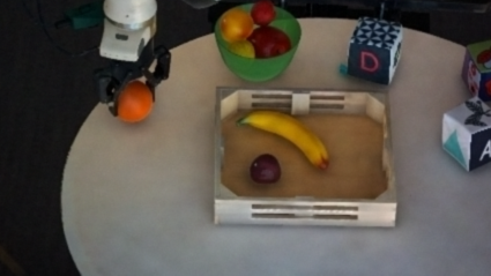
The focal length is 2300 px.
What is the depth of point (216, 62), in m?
4.107
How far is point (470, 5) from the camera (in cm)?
428.8
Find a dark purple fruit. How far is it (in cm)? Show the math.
Position in the image: (267, 166)
Edges: (248, 169), (281, 169)
Apparent size = 281 - 248 = 33 px
Real size ≈ 5.5 cm
Distance = focal length · real size / apparent size = 2300 · 5.5 / 33 = 383.3 cm
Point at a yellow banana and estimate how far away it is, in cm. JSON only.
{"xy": [317, 154], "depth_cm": 389.0}
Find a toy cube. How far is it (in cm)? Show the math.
Position in the image: (461, 127)
Edges: (459, 104), (487, 162)
Apparent size = √((487 - 459)² + (162 - 104)²) = 64 px
Real size ≈ 11.1 cm
Distance = focal length · real size / apparent size = 2300 · 11.1 / 64 = 398.9 cm
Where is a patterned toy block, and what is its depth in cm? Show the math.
Position in the image: (370, 37)
Edges: (364, 79), (382, 19)
Apparent size = √((382 - 364)² + (79 - 19)²) = 63 px
Real size ≈ 11.1 cm
Distance = focal length · real size / apparent size = 2300 · 11.1 / 63 = 405.2 cm
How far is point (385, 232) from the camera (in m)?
3.805
